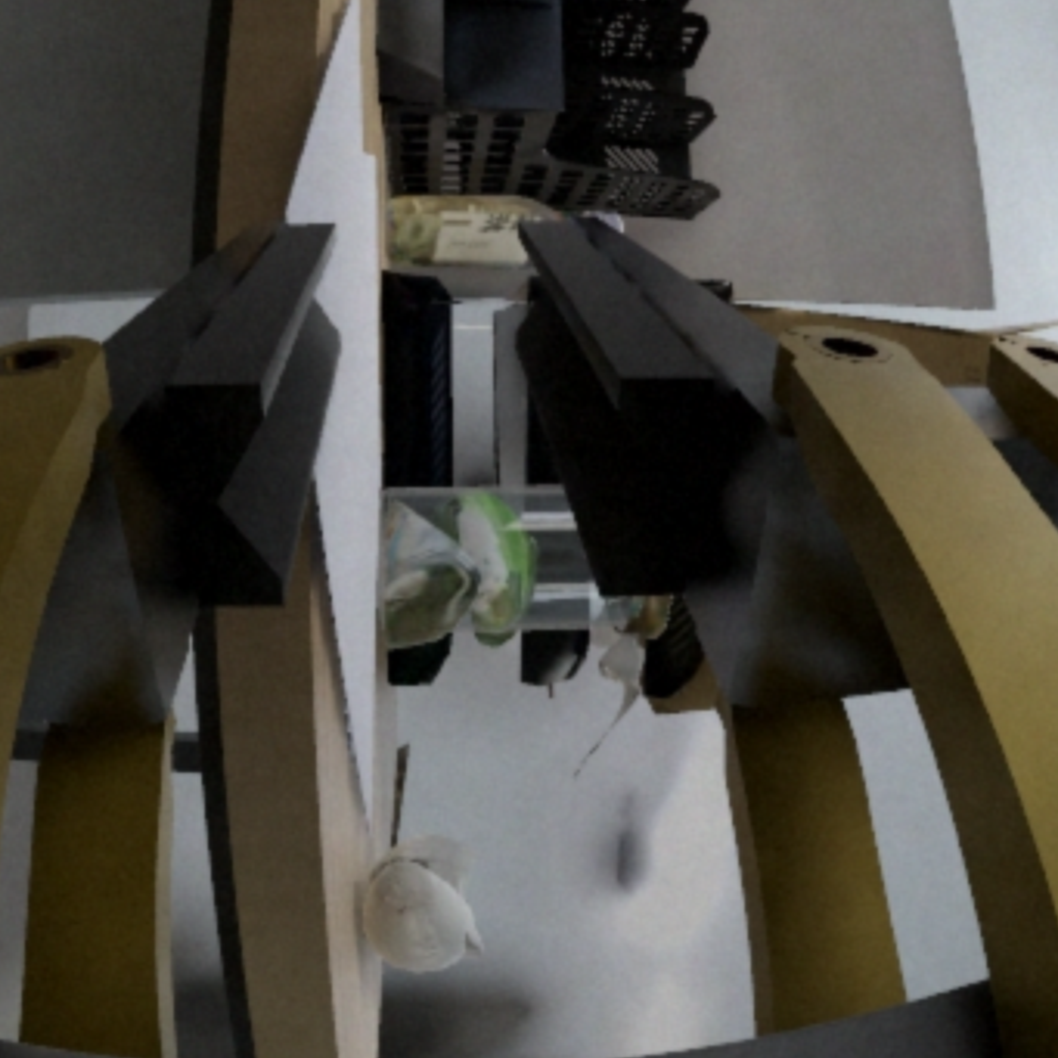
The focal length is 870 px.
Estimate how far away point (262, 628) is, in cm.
21.5
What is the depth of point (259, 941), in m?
0.213
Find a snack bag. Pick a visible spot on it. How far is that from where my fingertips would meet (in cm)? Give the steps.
Where the fingertips would meet: pixel (428, 287), depth ≈ 12.7 cm
Snack bag: pixel (451, 591), depth ≈ 54.2 cm
Forward = object depth - fingertip depth = 54.2 - 12.7 = 41.5 cm
Right of the fingertips ≈ -0.3 cm
Down from the fingertips ≈ 11.0 cm
Distance = sqrt(forward^2 + right^2 + down^2) = sqrt(41.5^2 + (-0.3)^2 + 11.0^2) = 42.9 cm
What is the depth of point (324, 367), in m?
0.113
